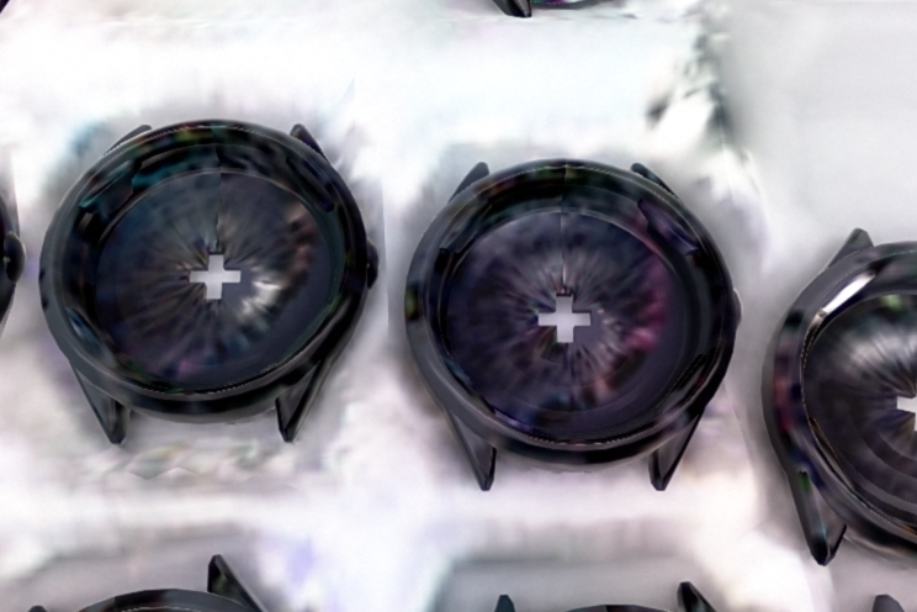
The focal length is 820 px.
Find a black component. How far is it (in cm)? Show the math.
Pixel: (143, 317)
Endpoints: (38, 283), (378, 278)
Apparent span = √((378 - 38)² + (283 - 278)²) = 340 px
Real span ≈ 4.7 cm
Distance from the camera = focal length × real span / apparent span = 820 × 4.7 / 340 = 11.3 cm
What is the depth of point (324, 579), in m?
0.105
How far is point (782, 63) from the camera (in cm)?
12.6
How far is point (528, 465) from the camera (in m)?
0.112
